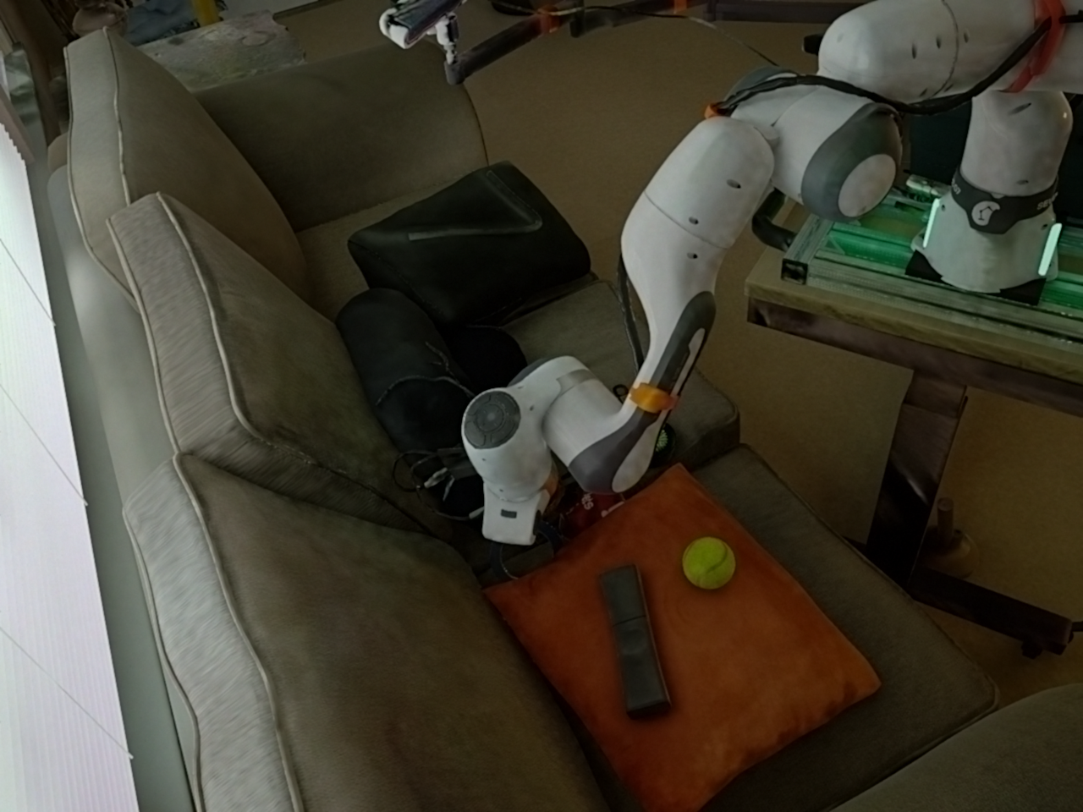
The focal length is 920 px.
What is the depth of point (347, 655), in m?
0.889
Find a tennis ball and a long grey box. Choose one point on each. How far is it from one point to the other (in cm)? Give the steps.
Tennis ball: at (703, 561), depth: about 112.3 cm
Long grey box: at (642, 702), depth: about 103.9 cm
Gap across the image: about 16.9 cm
Depth gap = 112.3 - 103.9 = 8.4 cm
Distance = sqrt(gap across the image^2 + depth gap^2) = sqrt(16.9^2 + 8.4^2) = 18.9 cm
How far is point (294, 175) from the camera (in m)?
2.043
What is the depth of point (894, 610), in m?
1.263
